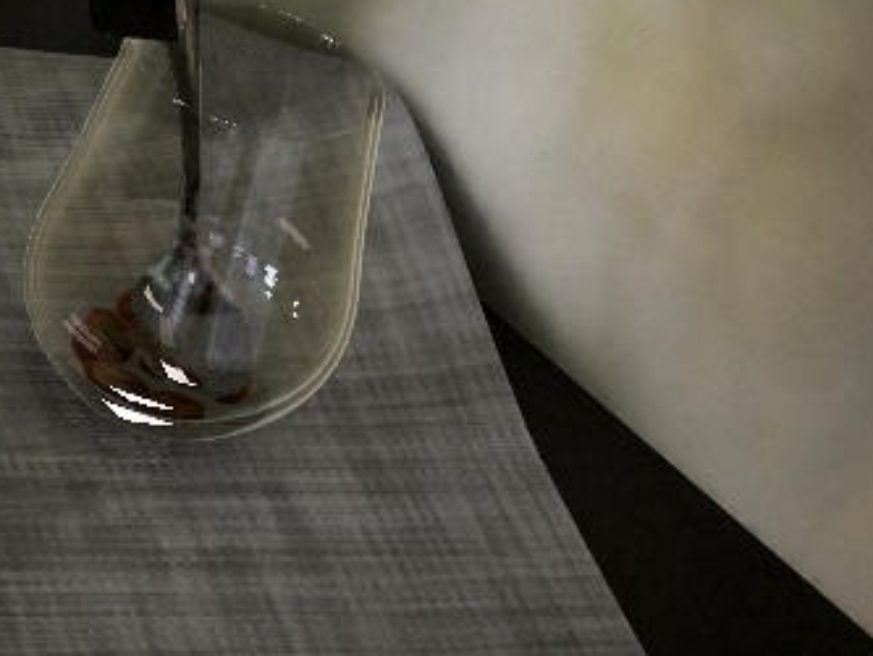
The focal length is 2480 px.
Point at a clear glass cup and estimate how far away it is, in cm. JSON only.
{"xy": [166, 268], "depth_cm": 63.4}
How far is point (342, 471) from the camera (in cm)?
69.5
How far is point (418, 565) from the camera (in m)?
0.669
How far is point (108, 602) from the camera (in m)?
0.626
